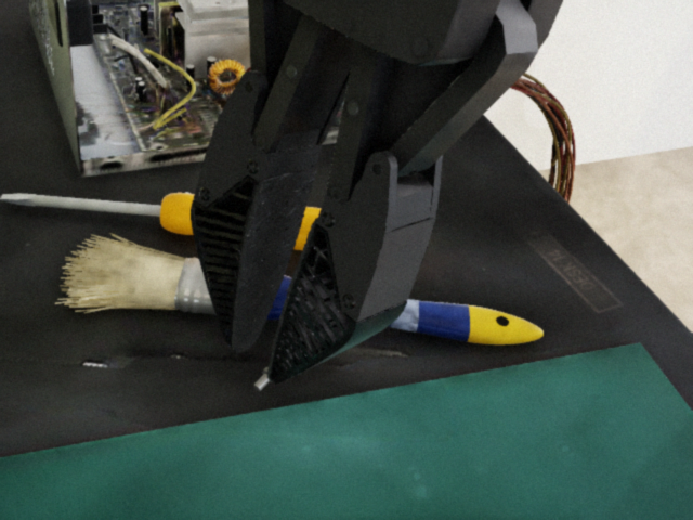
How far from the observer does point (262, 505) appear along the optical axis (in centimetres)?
27.0

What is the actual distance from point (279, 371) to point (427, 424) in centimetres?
5.6

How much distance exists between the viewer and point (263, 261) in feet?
0.945

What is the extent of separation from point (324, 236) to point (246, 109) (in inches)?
1.77

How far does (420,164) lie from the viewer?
0.800 feet

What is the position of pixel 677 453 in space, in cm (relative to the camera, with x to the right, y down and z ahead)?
(11.6, 6.8, 30.6)

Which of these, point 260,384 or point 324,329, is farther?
point 260,384

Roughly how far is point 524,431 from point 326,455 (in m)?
0.071

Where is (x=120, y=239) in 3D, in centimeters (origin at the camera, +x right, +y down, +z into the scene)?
(-9.0, -0.8, 34.5)

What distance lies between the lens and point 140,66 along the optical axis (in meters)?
0.448

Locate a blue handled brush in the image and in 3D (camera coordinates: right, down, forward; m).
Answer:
(103, 267), at (-0.093, 0.003, 0.332)

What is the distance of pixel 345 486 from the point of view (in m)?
0.279

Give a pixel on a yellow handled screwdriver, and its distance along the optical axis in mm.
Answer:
(180,207), 353 mm

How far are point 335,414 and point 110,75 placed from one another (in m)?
0.231

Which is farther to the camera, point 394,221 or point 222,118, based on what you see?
point 222,118

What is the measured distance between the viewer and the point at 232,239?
0.934 feet

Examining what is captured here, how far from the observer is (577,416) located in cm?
31.3

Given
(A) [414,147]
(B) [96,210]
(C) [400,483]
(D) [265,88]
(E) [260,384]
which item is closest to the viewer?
(A) [414,147]

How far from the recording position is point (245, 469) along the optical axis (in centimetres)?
27.9
